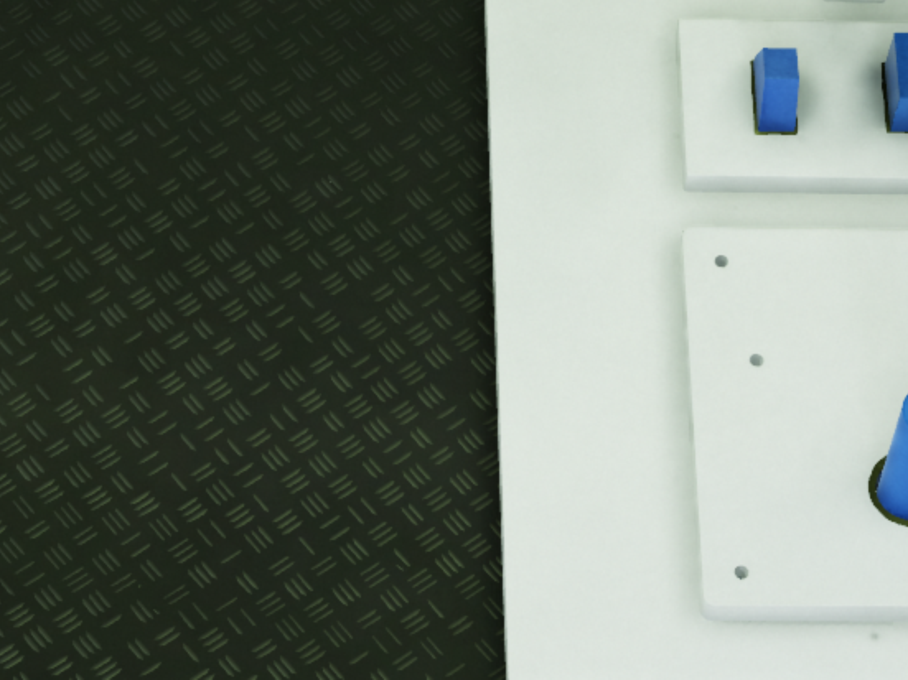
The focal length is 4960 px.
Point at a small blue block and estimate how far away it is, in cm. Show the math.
Location: (768, 86)
Opposite edges: (776, 47), (776, 131)
Span in pixels = 131 − 47 = 84 px
True span ≈ 2.3 cm
Depth = focal length × true span ÷ span in pixels = 4960 × 2.3 ÷ 84 = 135.8 cm
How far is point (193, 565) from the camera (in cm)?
125.0
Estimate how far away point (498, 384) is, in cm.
128.3
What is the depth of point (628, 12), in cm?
135.2
